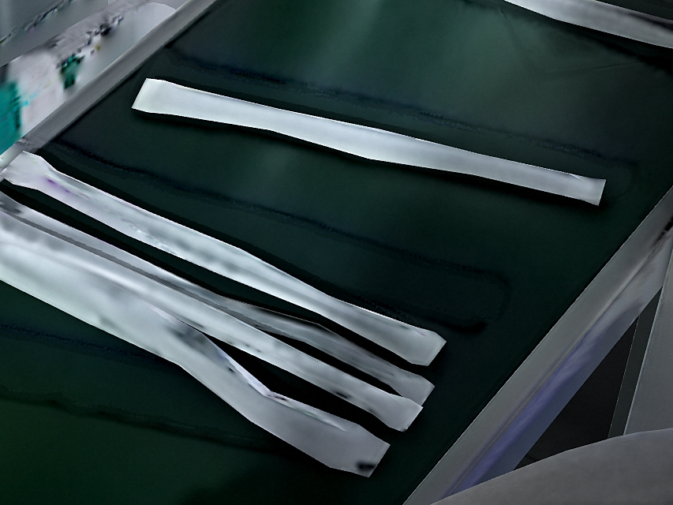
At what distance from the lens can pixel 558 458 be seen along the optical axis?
2.418 ft

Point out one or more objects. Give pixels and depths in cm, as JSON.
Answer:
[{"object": "white strip", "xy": [184, 307], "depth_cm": 120.9}]

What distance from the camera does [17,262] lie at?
1.236m

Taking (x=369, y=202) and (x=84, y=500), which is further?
(x=369, y=202)

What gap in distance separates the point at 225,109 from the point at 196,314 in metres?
0.174

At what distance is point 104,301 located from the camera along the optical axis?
3.987 ft

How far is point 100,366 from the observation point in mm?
1196

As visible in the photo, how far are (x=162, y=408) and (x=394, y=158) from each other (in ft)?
0.761

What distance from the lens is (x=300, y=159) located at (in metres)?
1.322

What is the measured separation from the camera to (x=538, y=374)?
119.3cm

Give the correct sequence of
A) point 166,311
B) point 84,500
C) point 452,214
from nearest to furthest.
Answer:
1. point 84,500
2. point 166,311
3. point 452,214

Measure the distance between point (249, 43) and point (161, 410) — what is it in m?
0.317

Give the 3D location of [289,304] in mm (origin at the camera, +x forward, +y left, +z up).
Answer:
(1235, 27, -29)

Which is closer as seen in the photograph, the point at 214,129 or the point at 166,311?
the point at 166,311

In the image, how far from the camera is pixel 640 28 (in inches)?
55.50

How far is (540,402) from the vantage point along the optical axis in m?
1.199

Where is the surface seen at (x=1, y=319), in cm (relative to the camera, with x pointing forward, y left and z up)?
(121.9, 18.7, -3.7)

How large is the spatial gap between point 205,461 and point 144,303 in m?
0.111
